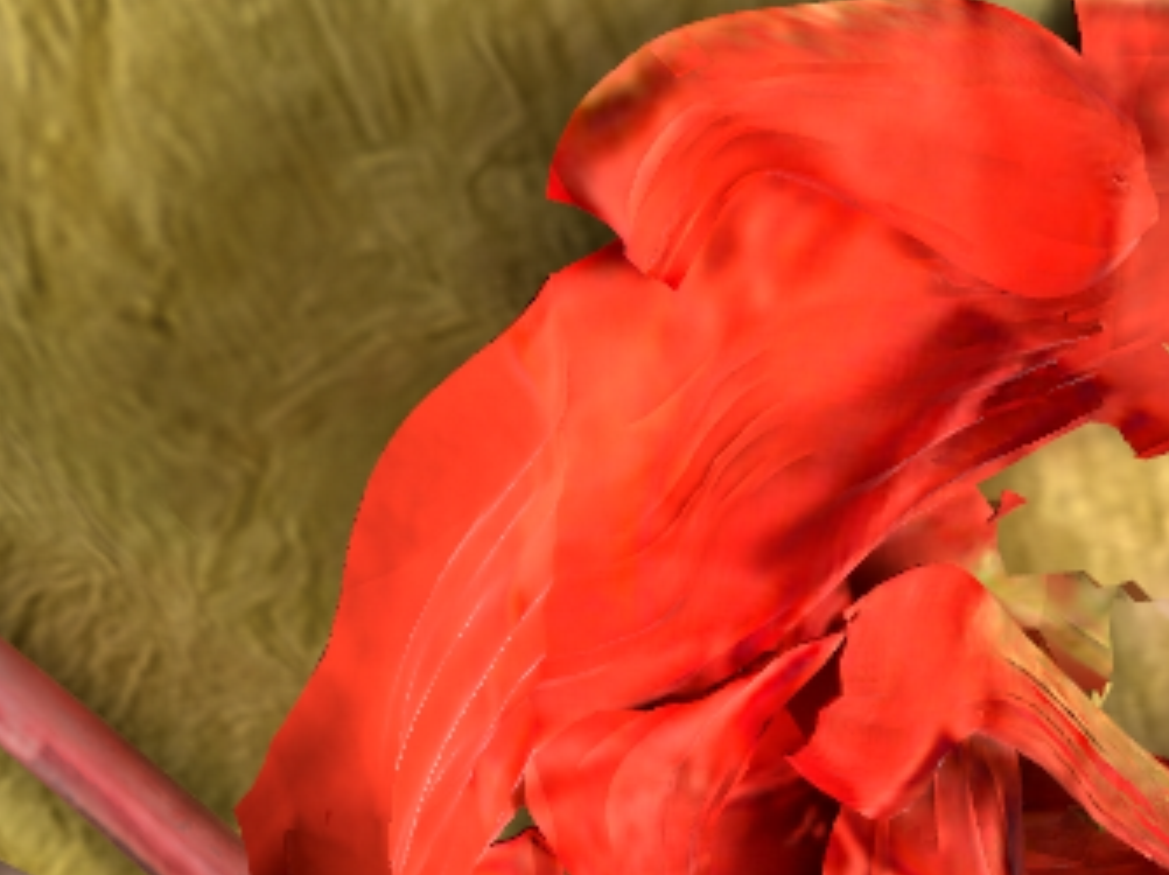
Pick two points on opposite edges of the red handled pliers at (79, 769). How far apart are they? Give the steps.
Actual span ≈ 1.3 cm
Opposite edges: (58, 794), (115, 728)
Span in pixels = √((115 − 58)² + (794 − 728)²) = 87 px
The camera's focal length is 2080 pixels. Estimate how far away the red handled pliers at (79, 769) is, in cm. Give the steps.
Distance from the camera = focal length × actual span ÷ span in pixels = 2080 × 1.3 ÷ 87 = 31.1 cm
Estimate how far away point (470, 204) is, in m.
0.24
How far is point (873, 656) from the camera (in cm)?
22.8
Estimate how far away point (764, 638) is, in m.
0.23
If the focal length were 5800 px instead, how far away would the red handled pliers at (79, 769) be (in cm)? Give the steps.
Distance from the camera = focal length × actual span ÷ span in pixels = 5800 × 1.3 ÷ 87 = 86.7 cm
